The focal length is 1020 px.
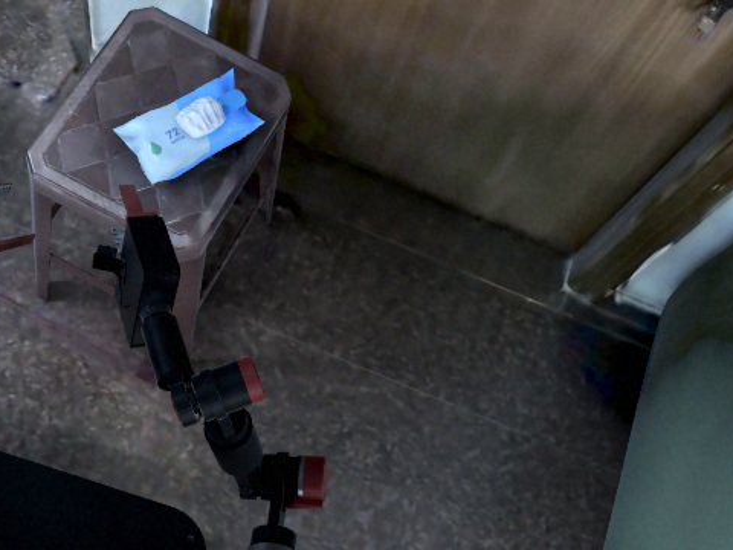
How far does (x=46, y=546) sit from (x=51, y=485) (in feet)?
0.301

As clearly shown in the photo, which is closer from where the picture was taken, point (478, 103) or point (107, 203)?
point (107, 203)

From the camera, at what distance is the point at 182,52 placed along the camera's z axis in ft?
5.418

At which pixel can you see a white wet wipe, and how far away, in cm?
(209, 113), 153.8 cm

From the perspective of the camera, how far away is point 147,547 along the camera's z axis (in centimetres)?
155.5

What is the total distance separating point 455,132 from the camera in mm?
2010

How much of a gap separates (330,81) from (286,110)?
34.3 cm

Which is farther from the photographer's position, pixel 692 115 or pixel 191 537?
pixel 692 115

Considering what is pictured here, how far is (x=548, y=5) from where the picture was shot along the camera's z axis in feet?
5.340

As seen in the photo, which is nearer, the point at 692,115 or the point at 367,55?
the point at 692,115

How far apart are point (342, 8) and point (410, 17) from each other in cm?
12.5

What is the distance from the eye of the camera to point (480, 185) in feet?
7.045

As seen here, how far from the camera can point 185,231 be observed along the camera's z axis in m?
1.536

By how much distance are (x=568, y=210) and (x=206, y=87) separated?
869mm

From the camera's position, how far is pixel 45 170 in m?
1.523

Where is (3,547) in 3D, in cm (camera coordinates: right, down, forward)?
(-37.6, 28.3, 105.1)

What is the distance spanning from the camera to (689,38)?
159.2 centimetres

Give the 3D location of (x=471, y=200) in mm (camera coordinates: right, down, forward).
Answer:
(225, -160, 2212)
